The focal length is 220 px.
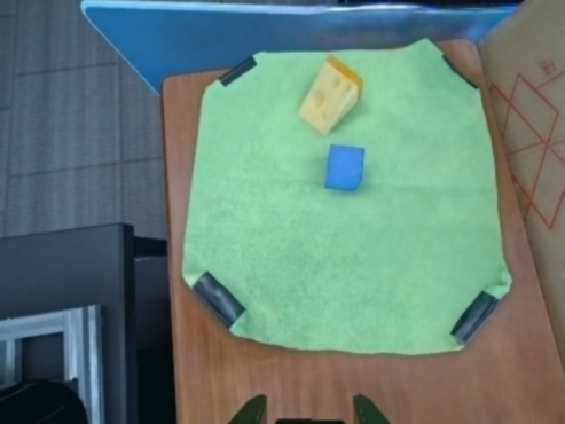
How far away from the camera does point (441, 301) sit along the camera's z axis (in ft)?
0.549

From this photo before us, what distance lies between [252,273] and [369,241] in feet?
0.362

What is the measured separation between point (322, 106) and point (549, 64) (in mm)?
187

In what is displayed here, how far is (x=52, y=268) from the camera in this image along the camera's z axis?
283 mm

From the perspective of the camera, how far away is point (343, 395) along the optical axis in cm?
16.6

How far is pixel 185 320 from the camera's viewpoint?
19.8 centimetres

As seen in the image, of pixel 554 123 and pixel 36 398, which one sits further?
pixel 36 398

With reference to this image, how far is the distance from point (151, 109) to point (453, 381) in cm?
133.5

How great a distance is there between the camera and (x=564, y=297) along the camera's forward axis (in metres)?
0.148

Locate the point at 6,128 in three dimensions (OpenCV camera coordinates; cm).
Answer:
(-122.0, -35.7, 118.5)

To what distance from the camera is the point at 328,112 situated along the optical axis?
0.206 m

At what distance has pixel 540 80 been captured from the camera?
0.544 feet

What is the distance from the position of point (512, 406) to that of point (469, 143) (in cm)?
23.3

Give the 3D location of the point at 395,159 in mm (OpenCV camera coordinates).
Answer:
(113, -48, 200)

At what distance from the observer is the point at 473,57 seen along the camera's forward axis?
213 mm

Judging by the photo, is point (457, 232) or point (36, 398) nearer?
point (457, 232)

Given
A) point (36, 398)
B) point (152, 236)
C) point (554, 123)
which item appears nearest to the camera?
point (554, 123)
